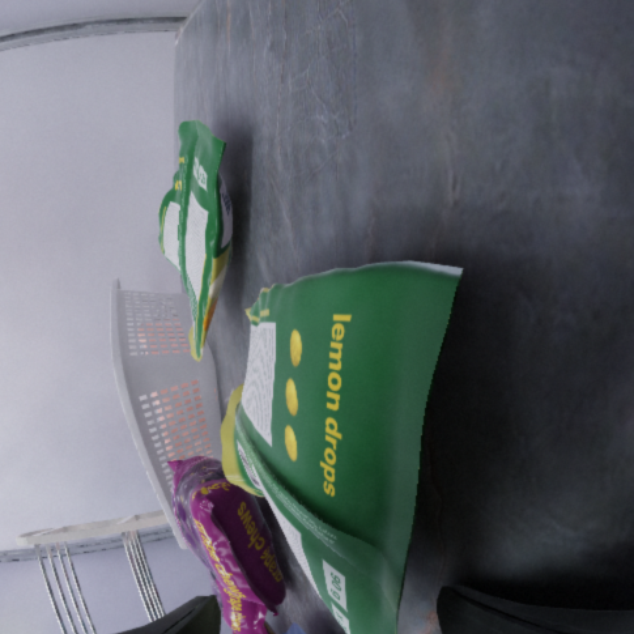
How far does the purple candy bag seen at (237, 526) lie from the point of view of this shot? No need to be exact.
0.28 meters.
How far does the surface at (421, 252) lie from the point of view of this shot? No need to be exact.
0.09 meters.
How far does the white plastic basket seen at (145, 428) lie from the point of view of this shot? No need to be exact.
0.37 meters.
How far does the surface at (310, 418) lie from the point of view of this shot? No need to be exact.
0.09 meters.
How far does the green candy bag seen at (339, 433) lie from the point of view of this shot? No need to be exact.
0.08 meters.
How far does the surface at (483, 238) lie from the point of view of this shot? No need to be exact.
0.08 meters.
